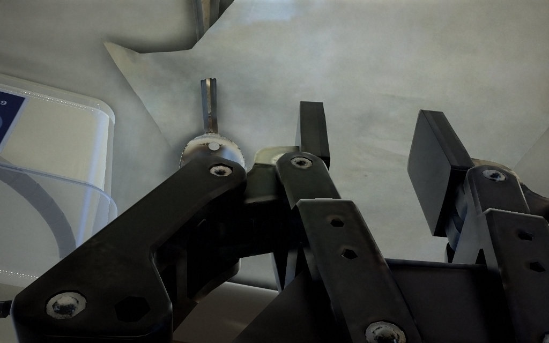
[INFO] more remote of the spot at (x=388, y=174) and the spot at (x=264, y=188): the spot at (x=388, y=174)
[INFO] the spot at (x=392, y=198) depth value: 315 mm
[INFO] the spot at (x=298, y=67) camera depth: 243 mm
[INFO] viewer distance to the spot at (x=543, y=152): 293 mm
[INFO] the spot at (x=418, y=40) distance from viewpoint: 238 mm
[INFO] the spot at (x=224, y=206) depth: 119 mm
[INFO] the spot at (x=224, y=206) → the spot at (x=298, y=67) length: 136 mm
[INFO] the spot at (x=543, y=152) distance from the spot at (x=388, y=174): 82 mm
